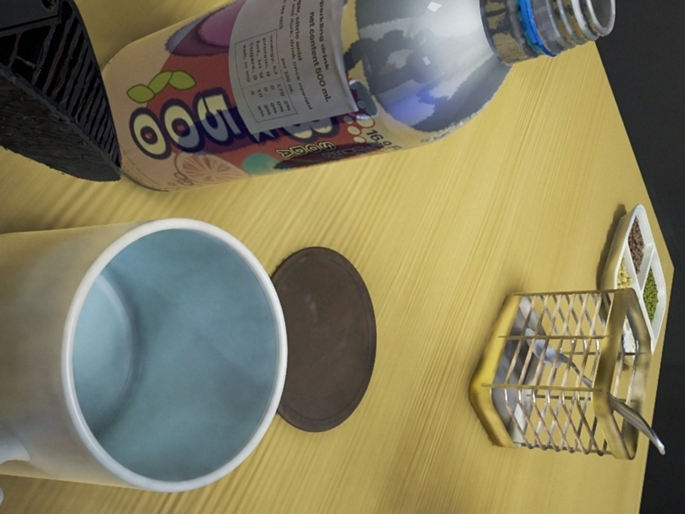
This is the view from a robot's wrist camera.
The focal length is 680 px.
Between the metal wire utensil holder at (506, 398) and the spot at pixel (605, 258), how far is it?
0.36 m

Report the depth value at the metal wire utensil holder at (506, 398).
0.48 m

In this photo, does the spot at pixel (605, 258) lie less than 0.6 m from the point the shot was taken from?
nope

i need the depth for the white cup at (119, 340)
0.27 m

